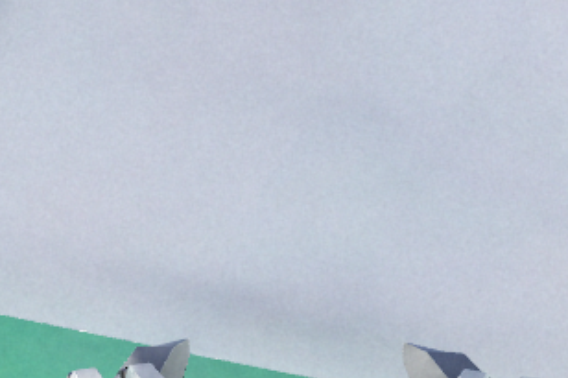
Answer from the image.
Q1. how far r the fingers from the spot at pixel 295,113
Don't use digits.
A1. ten centimetres

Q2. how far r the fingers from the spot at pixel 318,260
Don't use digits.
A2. six centimetres

